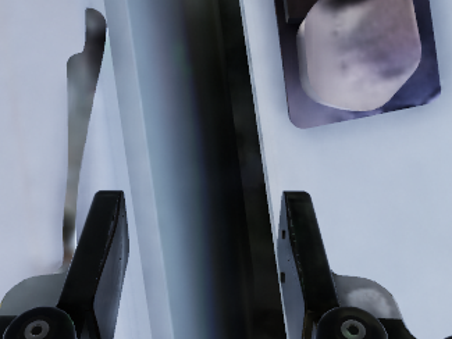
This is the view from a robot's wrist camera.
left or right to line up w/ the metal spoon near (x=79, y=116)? left
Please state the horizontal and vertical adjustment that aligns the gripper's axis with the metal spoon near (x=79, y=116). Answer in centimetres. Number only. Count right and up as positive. -5.3, -1.8
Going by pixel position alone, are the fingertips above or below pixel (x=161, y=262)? Above
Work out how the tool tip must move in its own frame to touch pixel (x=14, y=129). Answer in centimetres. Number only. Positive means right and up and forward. -8.5, -2.8, 9.3
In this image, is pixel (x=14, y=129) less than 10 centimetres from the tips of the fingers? No
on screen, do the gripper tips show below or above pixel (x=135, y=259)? Above
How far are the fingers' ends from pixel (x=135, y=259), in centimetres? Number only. 12.0
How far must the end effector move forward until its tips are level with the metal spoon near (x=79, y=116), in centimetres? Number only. 8.7
